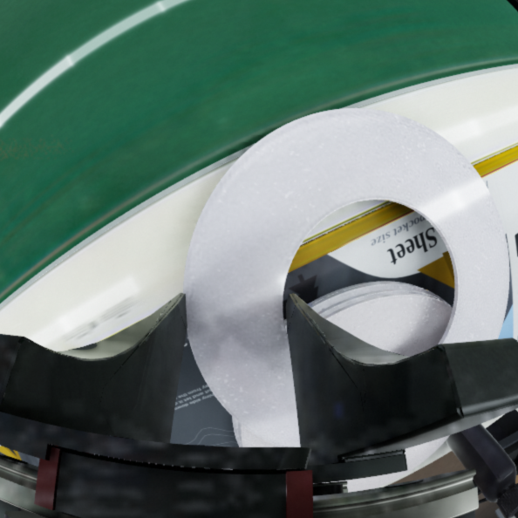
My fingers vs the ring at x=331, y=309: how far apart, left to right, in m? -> Close to 0.056 meters right.
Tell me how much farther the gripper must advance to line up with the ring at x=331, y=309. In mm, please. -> Approximately 10 millimeters.
